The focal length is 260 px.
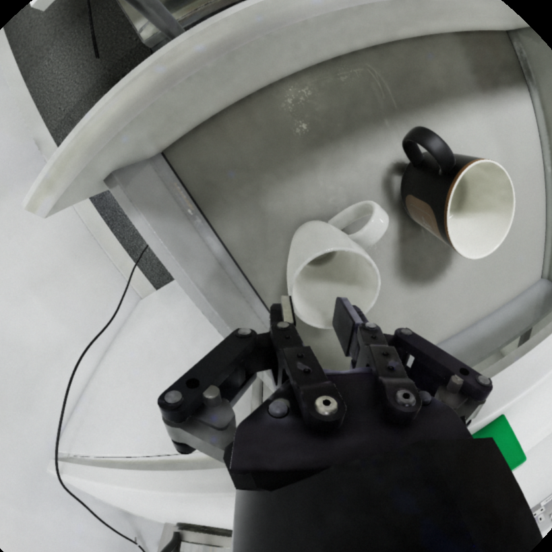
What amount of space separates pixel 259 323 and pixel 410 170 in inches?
9.40

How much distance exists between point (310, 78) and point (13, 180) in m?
1.00

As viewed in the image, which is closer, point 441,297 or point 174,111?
point 174,111

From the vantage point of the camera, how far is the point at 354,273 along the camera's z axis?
229mm

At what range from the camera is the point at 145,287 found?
1.03 meters

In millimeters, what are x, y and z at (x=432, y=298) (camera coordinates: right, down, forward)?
(221, 30, 315)

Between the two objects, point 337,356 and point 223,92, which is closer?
point 223,92

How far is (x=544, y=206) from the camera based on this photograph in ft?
0.78

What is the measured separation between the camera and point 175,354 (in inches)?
18.50

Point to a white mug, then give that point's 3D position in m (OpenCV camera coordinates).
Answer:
[313,273], at (0.038, -0.003, 0.263)

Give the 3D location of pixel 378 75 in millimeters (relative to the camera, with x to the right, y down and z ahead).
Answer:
(103, -200, 186)

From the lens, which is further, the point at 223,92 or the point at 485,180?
the point at 485,180

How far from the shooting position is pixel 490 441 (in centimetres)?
3.2

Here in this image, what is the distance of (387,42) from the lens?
0.17m

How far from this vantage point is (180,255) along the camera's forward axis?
8.38 inches

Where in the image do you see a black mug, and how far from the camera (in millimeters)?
(476, 206), 213 millimeters

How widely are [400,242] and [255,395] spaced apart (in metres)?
0.26

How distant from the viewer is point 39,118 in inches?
25.14

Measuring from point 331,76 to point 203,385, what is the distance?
265mm
